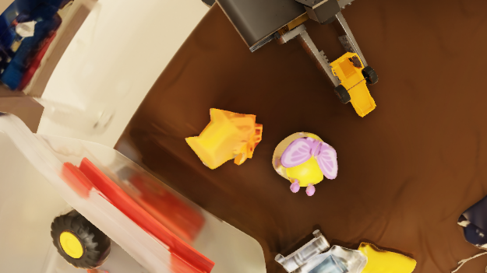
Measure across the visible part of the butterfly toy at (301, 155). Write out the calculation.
True size: about 5.7 cm
Endpoints: (286, 136), (321, 180)
Size in pixels = sqrt((321 - 286)^2 + (180 - 136)^2) = 56 px
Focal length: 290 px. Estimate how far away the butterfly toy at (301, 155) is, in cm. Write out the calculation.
Distance from the camera = focal length * true size / size in pixels = 290 * 5.7 / 56 = 29.5 cm
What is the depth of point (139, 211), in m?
0.17
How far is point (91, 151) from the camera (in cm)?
24.5
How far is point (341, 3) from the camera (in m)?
0.26
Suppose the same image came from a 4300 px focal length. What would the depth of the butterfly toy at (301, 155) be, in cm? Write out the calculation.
Distance from the camera = focal length * true size / size in pixels = 4300 * 5.7 / 56 = 437.7 cm
